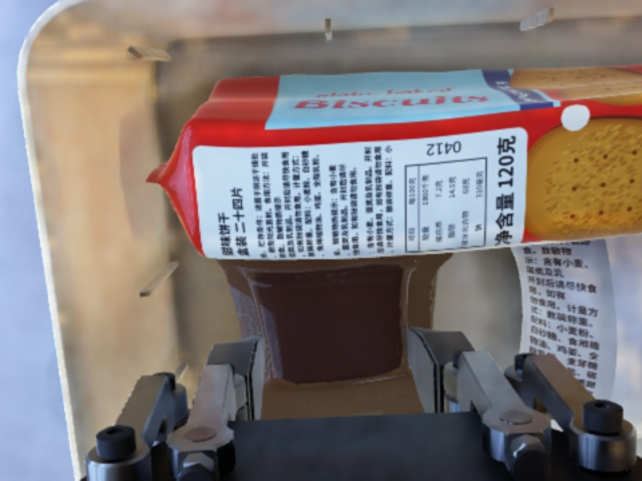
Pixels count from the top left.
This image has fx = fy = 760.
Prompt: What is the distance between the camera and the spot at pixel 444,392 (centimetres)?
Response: 17.7 cm

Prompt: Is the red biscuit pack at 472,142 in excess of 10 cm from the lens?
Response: yes

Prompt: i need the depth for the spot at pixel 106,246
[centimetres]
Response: 20.5 cm

